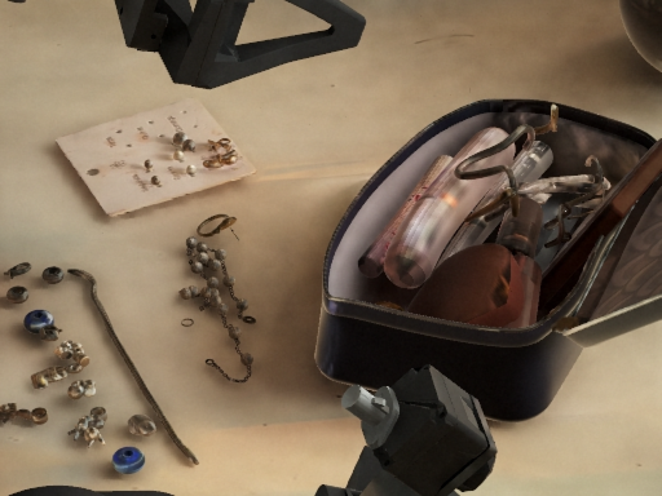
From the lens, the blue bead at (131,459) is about 39.7 inches away.
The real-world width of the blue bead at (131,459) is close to 0.6 inches.
